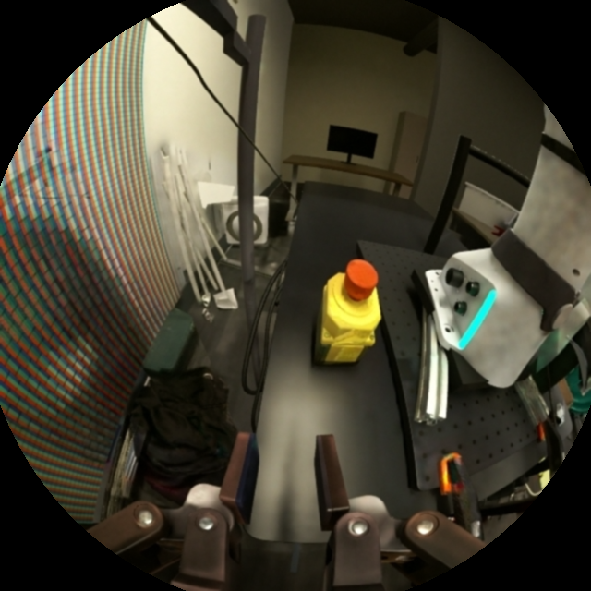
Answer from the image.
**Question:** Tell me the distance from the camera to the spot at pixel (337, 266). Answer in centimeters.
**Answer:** 40.3 centimetres

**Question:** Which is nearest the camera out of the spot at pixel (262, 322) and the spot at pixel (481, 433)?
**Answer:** the spot at pixel (481, 433)

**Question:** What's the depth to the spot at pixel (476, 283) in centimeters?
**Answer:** 18.4 centimetres

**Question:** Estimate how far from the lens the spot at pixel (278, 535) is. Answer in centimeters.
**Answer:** 10.2 centimetres

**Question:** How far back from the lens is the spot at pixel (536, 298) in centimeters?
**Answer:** 10.9 centimetres

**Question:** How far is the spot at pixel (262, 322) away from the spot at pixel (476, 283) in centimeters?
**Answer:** 125.1 centimetres

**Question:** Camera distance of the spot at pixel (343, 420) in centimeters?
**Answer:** 19.4 centimetres

